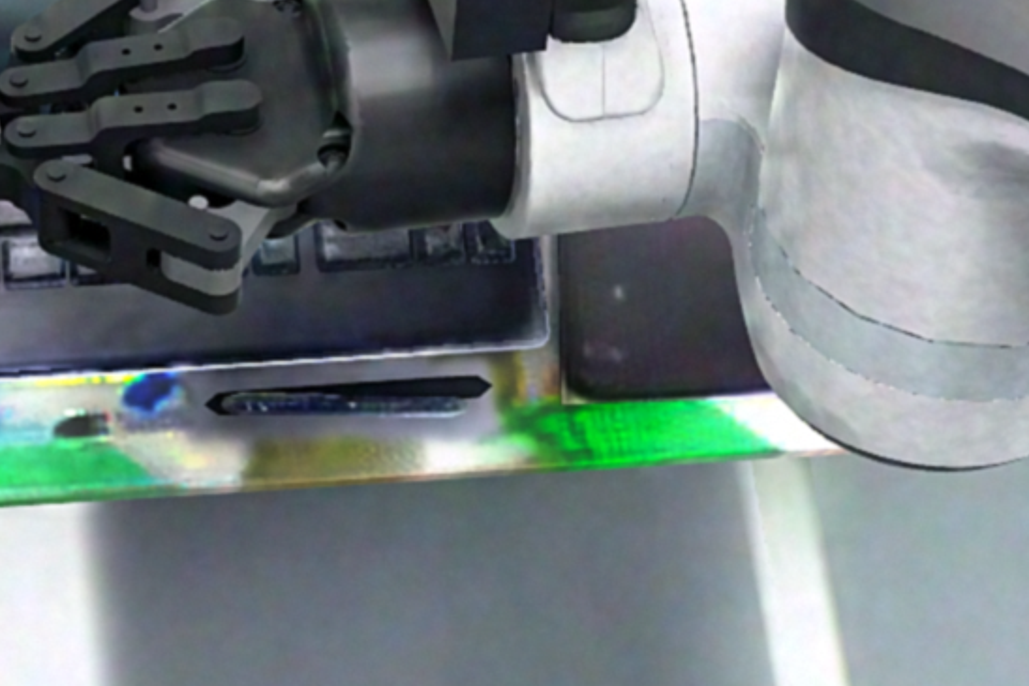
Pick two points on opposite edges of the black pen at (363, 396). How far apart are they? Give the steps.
Real size ≈ 9.9 cm
Edges: (214, 396), (482, 396)
Apparent size = 482 - 214 = 268 px
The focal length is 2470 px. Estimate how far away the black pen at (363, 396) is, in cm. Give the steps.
Distance from the camera = focal length · real size / apparent size = 2470 · 9.9 / 268 = 91.2 cm
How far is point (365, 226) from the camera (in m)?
0.674
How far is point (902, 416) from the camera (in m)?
0.616
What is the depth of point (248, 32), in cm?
69.5
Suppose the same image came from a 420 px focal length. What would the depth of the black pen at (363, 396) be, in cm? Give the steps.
Distance from the camera = focal length · real size / apparent size = 420 · 9.9 / 268 = 15.5 cm
